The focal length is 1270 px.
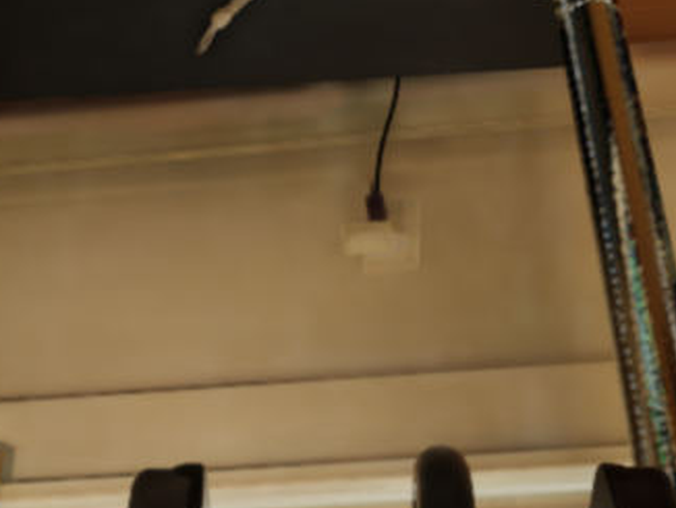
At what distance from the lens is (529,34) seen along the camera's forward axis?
132.1 cm

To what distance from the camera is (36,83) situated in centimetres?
137.5

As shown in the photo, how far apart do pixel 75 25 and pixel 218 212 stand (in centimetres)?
52.1

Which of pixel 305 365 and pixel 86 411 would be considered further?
pixel 305 365

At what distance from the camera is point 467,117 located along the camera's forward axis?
183.7 centimetres

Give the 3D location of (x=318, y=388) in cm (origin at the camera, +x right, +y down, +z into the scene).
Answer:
(-2.3, 15.8, 147.8)

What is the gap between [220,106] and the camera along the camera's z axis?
192.2cm

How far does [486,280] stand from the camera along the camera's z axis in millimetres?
1650

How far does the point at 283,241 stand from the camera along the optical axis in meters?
1.743

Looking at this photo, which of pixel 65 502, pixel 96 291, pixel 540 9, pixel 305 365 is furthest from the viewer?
pixel 96 291

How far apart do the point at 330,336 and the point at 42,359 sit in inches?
14.99

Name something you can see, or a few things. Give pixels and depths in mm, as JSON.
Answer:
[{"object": "twisted rope cord", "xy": [233, 5], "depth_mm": 1283}, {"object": "clothes rack", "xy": [650, 378], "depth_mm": 384}]

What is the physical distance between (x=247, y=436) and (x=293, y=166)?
519 millimetres

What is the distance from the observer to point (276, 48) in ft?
4.388

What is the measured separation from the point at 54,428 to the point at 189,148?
0.540 meters

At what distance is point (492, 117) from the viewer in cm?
183.1

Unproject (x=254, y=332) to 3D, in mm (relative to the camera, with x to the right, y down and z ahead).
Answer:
(-109, 102, 1641)
